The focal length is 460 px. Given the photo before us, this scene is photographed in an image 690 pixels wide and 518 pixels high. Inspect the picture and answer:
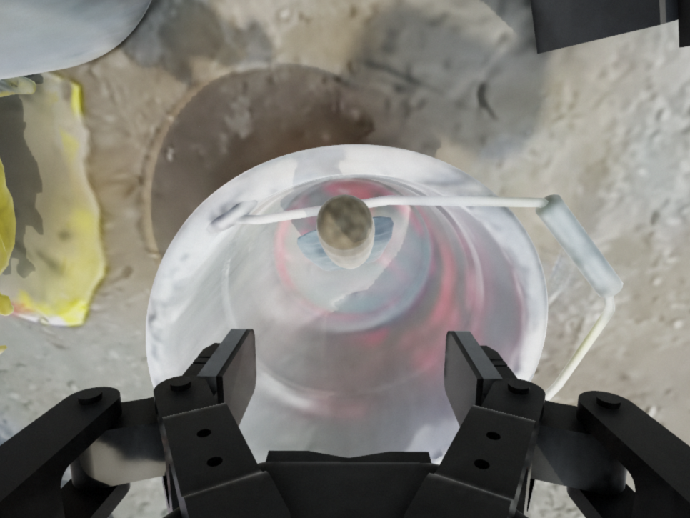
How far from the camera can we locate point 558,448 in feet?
0.337

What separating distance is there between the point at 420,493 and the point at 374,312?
0.487m

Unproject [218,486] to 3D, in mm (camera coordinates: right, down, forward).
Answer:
(-18, 33, 67)

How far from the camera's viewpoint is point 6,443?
0.089m

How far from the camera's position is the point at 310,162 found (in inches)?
10.82

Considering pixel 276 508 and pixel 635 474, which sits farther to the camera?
pixel 635 474

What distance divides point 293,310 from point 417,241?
16.0cm

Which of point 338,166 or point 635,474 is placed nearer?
point 635,474

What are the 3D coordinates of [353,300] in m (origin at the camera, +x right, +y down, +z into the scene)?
(0.011, 0.049, 0.546)

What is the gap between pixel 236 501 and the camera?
63mm

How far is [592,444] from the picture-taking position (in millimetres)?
100

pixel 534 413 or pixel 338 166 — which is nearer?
pixel 534 413

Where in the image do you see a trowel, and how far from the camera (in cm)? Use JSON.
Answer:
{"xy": [347, 244], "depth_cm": 23.0}

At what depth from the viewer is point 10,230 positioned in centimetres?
42.7

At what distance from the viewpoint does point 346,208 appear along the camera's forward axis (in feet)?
0.743

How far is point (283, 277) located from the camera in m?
0.532

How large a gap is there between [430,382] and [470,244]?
14.0 centimetres

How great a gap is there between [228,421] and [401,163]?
216 millimetres
